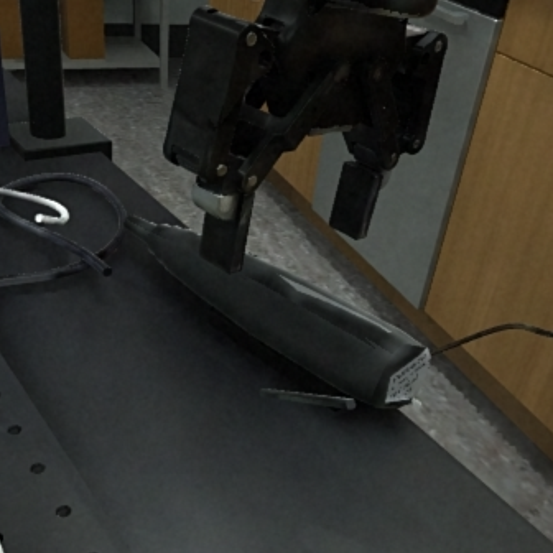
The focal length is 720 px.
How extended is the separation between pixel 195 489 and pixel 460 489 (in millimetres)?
117

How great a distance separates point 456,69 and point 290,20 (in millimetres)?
1257

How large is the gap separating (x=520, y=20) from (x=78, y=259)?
1112mm

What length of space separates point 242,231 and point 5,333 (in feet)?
0.489

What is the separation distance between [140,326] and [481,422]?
4.195 feet

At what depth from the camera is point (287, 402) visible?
0.352m

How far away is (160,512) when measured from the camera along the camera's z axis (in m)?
0.283

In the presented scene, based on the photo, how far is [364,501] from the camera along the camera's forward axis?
0.301 metres

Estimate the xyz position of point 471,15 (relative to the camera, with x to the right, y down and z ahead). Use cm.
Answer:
(36.3, -48.0, 140.3)

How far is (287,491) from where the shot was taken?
301 millimetres

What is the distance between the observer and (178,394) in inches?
13.70

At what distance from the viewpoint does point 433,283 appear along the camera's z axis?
63.68 inches

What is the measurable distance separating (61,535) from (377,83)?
0.225 m

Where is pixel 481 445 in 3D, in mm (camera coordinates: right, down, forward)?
(424, 350, 1464)

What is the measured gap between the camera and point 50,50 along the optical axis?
0.554m

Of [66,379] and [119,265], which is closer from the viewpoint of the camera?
[66,379]

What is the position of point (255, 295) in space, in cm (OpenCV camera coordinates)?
(-1.0, 1.0, 36.6)

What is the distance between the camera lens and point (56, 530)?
0.254 m

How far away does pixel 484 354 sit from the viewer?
58.52 inches
